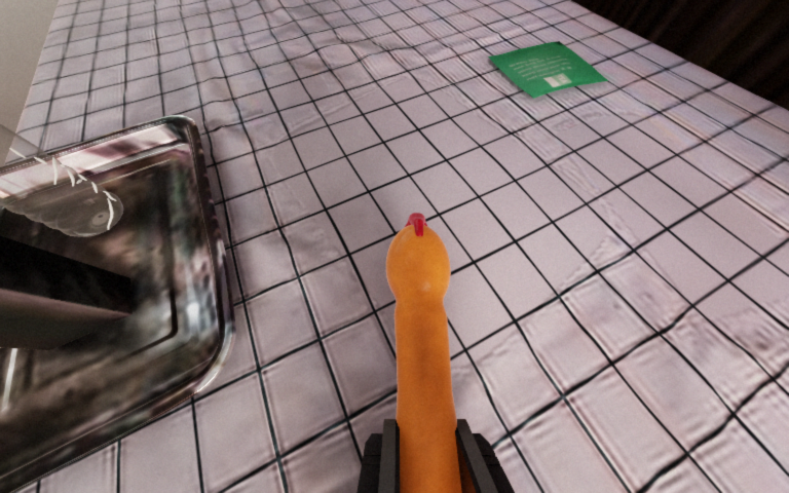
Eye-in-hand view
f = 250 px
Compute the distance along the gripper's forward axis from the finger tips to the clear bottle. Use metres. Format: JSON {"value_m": 0.049}
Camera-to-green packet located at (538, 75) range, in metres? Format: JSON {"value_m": 0.273}
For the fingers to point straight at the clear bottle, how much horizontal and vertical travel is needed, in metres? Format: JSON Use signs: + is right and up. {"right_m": -0.233, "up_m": 0.126}
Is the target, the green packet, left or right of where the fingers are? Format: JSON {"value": "right"}
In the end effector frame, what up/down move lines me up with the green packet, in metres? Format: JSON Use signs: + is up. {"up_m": 0.278}
